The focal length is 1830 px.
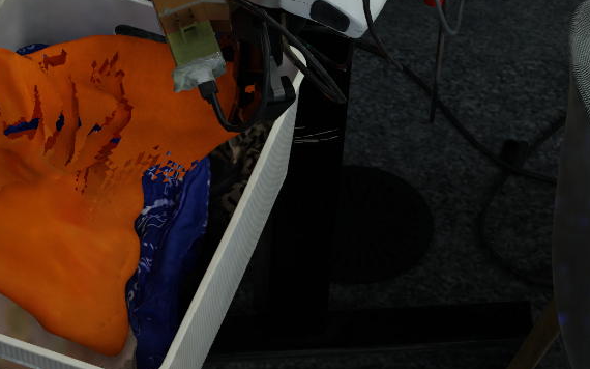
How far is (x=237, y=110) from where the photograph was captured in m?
1.492

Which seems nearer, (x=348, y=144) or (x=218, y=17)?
(x=218, y=17)

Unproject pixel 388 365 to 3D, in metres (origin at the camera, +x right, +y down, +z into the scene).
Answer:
(0.126, 0.242, 2.458)

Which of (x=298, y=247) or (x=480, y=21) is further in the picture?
(x=480, y=21)

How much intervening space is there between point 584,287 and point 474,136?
3.159 feet

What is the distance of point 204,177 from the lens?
1.612 m

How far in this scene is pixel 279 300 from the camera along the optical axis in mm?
2330

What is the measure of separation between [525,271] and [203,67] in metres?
1.329

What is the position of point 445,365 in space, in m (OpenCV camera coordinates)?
(0.202, 0.243, 2.463)

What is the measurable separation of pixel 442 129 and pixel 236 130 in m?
1.485

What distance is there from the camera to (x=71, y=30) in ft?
5.718

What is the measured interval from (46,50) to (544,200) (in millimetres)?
1367

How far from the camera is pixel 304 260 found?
2278 mm

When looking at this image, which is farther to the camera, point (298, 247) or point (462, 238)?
point (462, 238)

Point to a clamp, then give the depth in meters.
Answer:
(432, 111), 1.953 meters

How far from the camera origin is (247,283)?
254.0 cm

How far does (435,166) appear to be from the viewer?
2704mm

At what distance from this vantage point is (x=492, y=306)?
8.007 ft
